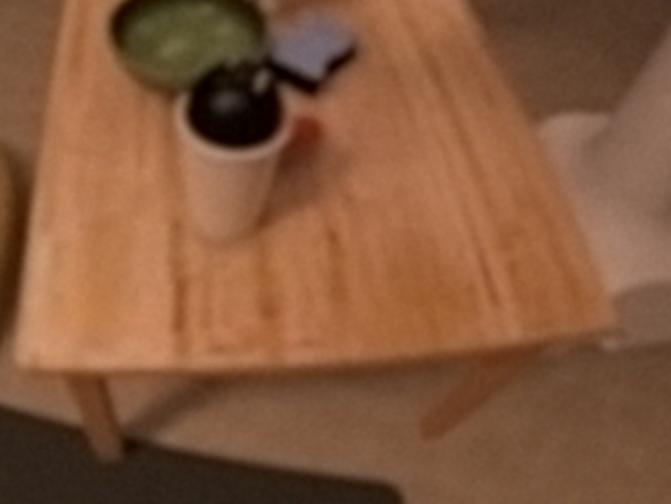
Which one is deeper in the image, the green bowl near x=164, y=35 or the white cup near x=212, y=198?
the green bowl

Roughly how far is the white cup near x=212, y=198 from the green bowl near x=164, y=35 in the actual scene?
around 0.302 metres

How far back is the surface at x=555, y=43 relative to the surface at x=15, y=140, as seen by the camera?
around 0.564 metres

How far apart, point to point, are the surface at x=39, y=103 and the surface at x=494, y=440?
around 1.137 metres

